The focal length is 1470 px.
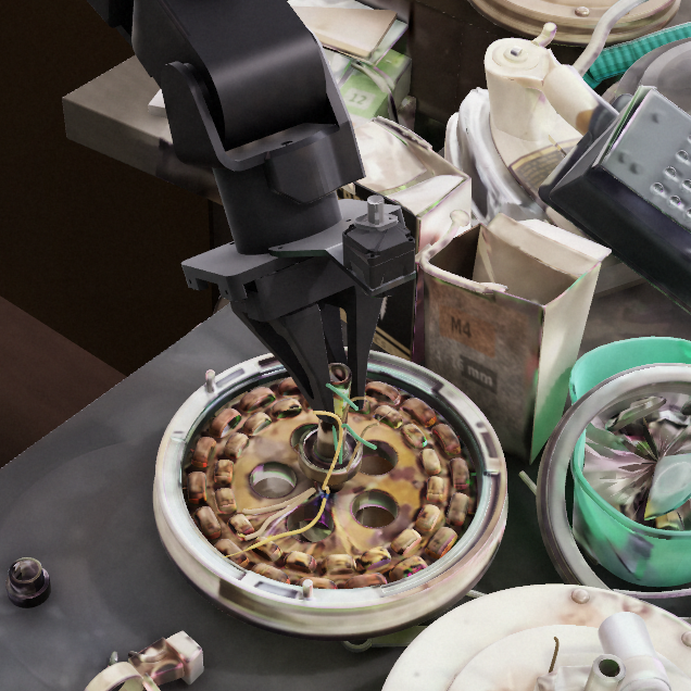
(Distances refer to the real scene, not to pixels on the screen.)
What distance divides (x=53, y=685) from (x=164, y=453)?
5.57 inches

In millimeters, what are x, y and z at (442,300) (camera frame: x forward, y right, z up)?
(862, 57, 26)

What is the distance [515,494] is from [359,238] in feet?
0.923

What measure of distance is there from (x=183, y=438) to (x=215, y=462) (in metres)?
0.023

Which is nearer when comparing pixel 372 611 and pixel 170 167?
pixel 372 611

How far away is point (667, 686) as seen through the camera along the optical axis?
0.668 meters

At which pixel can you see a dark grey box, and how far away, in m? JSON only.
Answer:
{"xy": [681, 188], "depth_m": 0.922}

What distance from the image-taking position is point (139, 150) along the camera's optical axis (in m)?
1.376

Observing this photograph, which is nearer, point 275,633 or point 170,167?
point 275,633

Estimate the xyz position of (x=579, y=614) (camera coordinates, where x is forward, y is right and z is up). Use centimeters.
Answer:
(74.7, 12.0, -13.7)

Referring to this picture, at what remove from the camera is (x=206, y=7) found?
2.340 ft

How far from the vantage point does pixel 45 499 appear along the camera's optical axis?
34.47 inches

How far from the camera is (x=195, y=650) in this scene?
771 mm

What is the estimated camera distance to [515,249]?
0.876 m

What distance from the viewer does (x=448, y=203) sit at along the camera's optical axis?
89.1 cm

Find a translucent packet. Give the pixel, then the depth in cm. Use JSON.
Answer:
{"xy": [678, 486], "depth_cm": 81.8}

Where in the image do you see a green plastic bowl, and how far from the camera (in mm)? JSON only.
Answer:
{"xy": [625, 550], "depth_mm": 820}

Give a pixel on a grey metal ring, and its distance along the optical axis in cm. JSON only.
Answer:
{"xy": [572, 573], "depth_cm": 80.2}

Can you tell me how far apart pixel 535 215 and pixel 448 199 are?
0.148 metres

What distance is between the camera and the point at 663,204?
3.015ft
